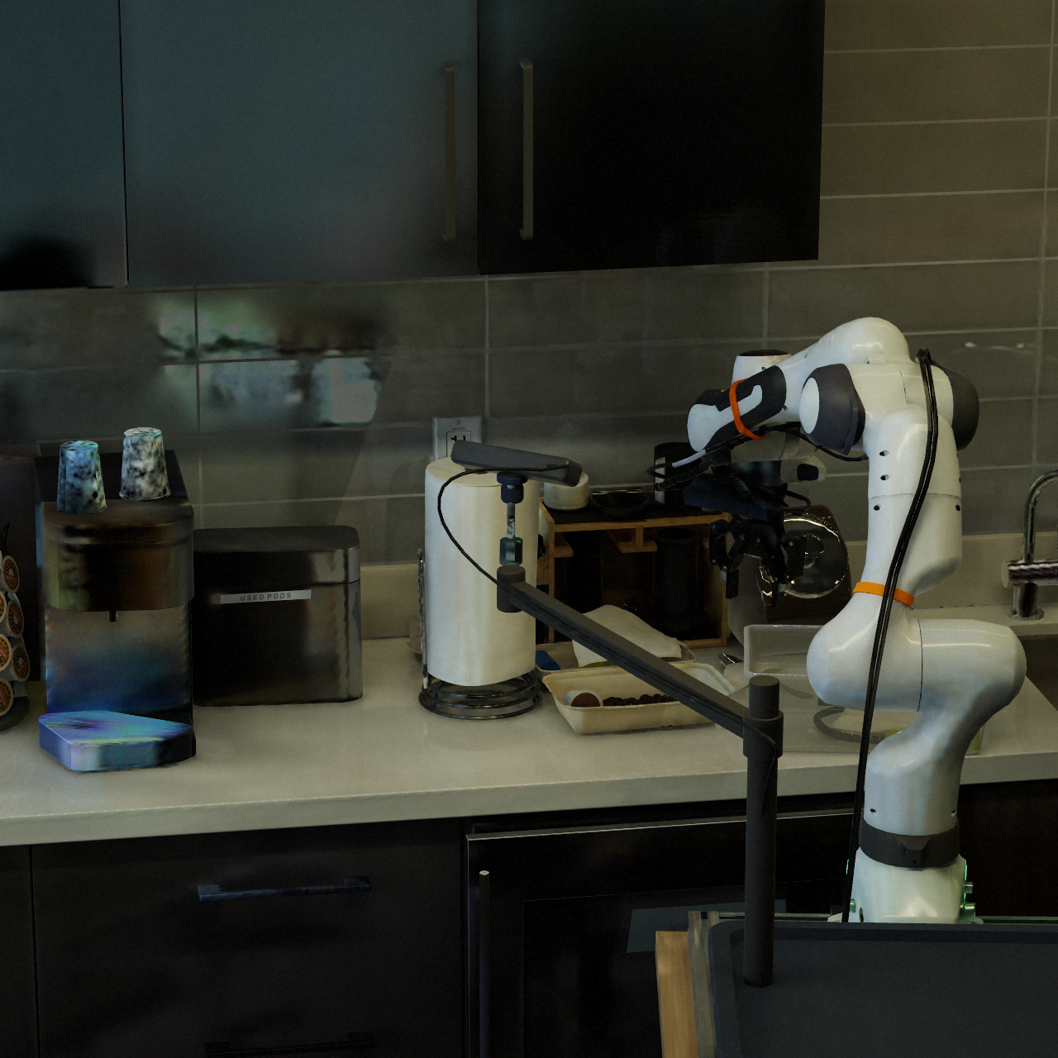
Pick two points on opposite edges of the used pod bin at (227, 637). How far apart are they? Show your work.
Real size ~ 16.8 cm
Edges: (274, 585), (278, 705)
Apparent size = sqrt((278 - 274)**2 + (705 - 585)**2) = 120 px
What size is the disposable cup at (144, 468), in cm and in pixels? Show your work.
Real size ~ 9.8 cm
Edges: (144, 427), (144, 501)
Apparent size = 501 - 427 = 74 px
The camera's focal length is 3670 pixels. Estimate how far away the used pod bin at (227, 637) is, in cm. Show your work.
Depth = focal length * real size / apparent size = 3670 * 16.8 / 120 = 513.8 cm
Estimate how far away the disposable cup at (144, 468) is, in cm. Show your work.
Depth = focal length * real size / apparent size = 3670 * 9.8 / 74 = 486.0 cm
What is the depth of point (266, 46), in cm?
458.8
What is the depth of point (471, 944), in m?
4.658
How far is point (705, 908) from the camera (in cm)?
471.0
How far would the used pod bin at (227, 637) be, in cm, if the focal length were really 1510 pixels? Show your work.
Depth = focal length * real size / apparent size = 1510 * 16.8 / 120 = 211.4 cm
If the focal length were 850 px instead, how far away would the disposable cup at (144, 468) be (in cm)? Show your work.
Depth = focal length * real size / apparent size = 850 * 9.8 / 74 = 112.6 cm
